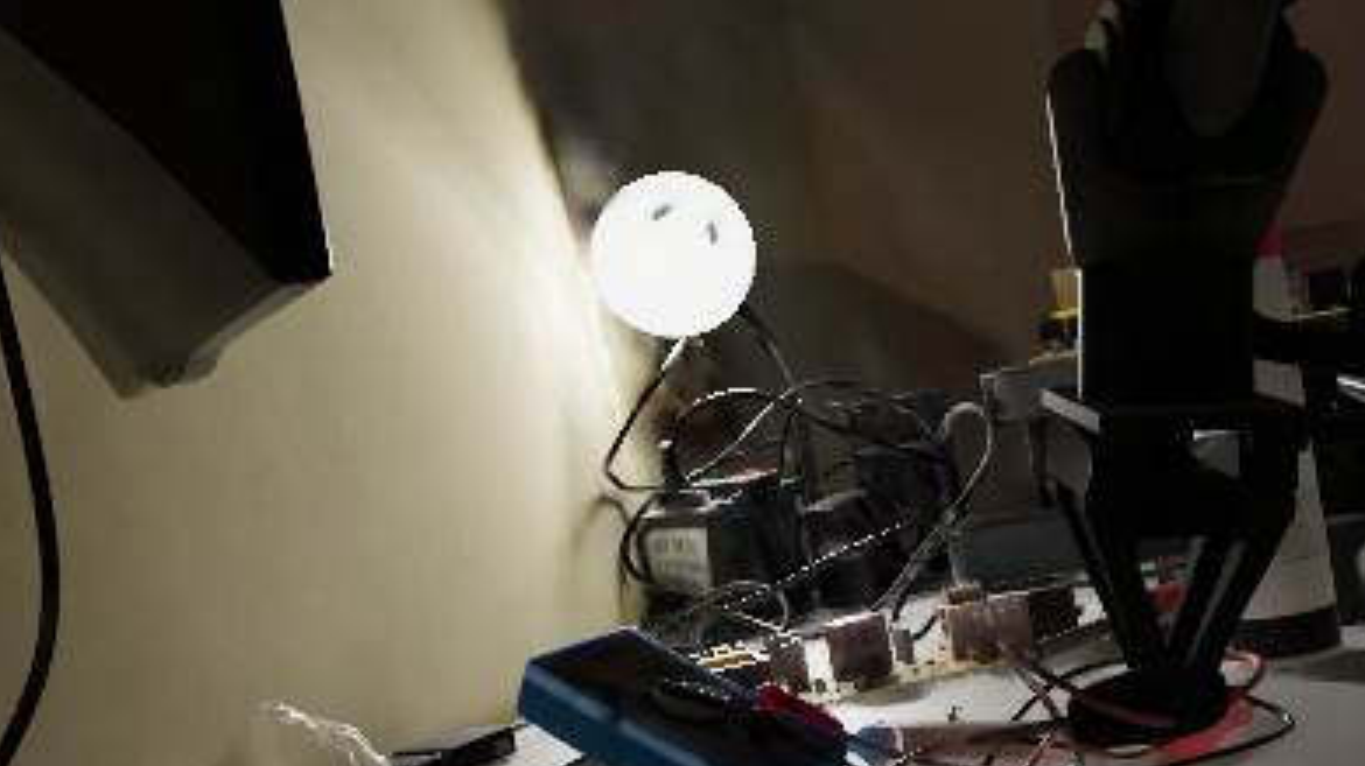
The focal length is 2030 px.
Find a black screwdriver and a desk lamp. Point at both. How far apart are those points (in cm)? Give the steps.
Black screwdriver: pixel (1125, 687), depth ≈ 66.1 cm
Desk lamp: pixel (659, 285), depth ≈ 140.9 cm
Gap across the image ≈ 34.0 cm
Depth gap = 140.9 - 66.1 = 74.8 cm
Straight-line distance = sqrt(gap across the image^2 + depth gap^2) = sqrt(34.0^2 + 74.8^2) = 82.2 cm
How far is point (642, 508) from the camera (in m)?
1.368
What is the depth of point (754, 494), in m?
1.379
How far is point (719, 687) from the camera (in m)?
0.831
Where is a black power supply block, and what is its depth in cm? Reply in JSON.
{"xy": [705, 533], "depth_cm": 133.9}
